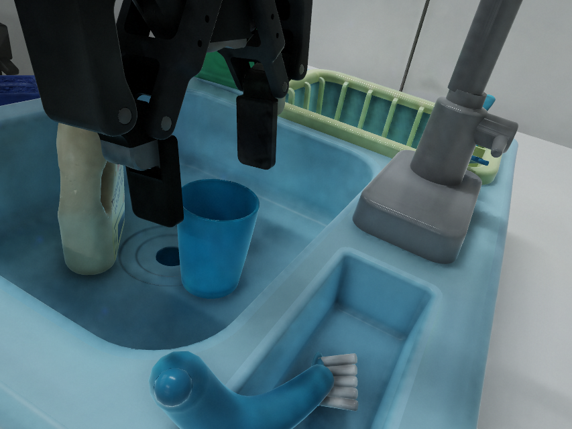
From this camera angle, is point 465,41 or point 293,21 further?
point 293,21

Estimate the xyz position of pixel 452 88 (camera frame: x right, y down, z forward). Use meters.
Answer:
(0.080, -0.060, 0.201)

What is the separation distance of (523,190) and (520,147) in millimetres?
191

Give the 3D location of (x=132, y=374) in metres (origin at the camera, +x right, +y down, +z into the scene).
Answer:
(-0.041, 0.042, 0.116)

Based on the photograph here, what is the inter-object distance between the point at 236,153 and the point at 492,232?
187 millimetres

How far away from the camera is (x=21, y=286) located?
21.2 cm

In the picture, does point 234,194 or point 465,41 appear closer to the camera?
point 465,41

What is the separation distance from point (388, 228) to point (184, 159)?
0.206 meters

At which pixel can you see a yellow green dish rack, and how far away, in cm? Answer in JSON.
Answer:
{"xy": [360, 139], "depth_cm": 28.0}

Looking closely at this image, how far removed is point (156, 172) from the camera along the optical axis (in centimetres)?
17.4

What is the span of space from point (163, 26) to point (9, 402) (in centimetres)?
12.5

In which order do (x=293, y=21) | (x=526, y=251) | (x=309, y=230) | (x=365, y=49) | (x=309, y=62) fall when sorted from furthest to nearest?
(x=309, y=62) → (x=365, y=49) → (x=526, y=251) → (x=309, y=230) → (x=293, y=21)

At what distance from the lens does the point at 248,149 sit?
0.772ft

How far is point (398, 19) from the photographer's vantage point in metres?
0.789

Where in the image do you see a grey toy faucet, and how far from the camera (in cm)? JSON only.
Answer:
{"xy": [424, 208], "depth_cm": 19.0}

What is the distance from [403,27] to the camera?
2.594ft

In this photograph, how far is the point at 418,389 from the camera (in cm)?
12.6

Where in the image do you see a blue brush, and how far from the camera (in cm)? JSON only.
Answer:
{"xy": [186, 381], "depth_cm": 7.8}

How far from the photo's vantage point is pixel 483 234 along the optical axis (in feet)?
0.695

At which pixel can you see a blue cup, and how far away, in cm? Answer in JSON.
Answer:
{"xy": [218, 247], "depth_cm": 20.3}

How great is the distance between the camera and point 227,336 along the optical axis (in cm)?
13.1
